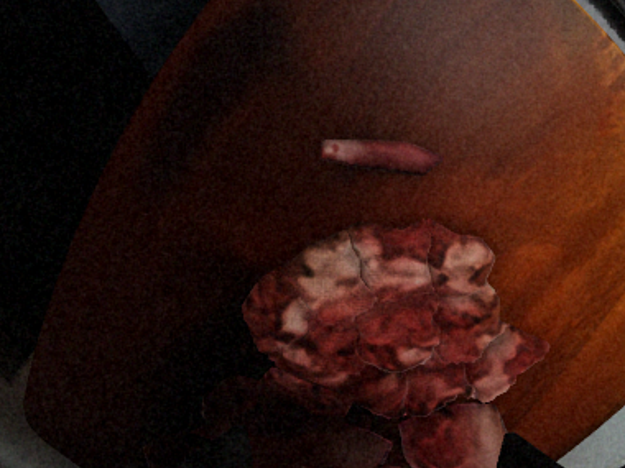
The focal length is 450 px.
**Question:** At what distance from the camera does pixel (x=615, y=340) appear? Measure in mm.
**Answer:** 186mm

**Question:** Estimate depth: the brown wooden cutting board at (x=469, y=81). Measure in mm.
**Answer:** 168mm

**Question:** Taking depth into account, what's the distance between the brown wooden cutting board at (x=469, y=81) and pixel (x=342, y=380)? Measure in mm.
**Answer:** 144mm

**Question:** Judge whether pixel (x=170, y=322) lies more than 100mm away from the camera. Answer yes or no.
**Answer:** yes

